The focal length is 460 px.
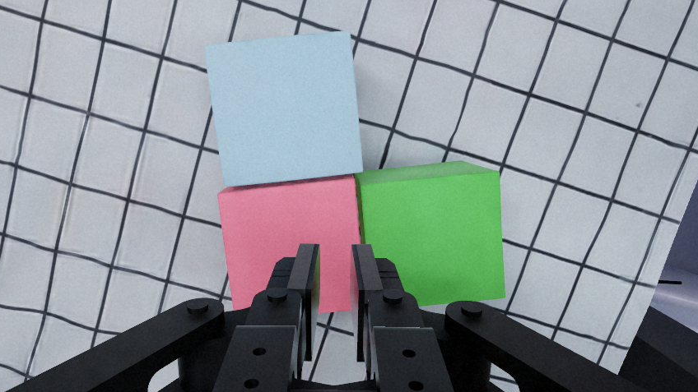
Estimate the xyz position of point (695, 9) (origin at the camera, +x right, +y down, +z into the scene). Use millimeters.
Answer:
(215, -116, 293)

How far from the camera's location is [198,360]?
0.345 ft

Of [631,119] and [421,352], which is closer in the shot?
[421,352]

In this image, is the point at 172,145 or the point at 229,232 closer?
the point at 229,232

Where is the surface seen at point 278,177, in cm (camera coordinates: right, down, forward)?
(-3.6, -1.0, 23.3)

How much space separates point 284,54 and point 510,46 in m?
0.154

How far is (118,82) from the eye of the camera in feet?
0.943

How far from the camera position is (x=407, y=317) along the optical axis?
107mm

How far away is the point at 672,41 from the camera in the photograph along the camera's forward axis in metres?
0.297

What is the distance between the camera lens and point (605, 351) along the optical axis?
1.084 feet

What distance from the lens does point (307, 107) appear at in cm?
22.8

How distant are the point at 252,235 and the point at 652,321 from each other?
52.1cm

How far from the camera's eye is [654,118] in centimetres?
30.6

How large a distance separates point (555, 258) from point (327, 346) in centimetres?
16.8

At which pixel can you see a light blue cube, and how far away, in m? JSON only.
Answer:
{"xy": [308, 80], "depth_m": 0.226}

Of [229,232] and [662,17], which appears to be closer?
[229,232]

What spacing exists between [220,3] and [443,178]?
17.5cm

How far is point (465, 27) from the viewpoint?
0.293 m
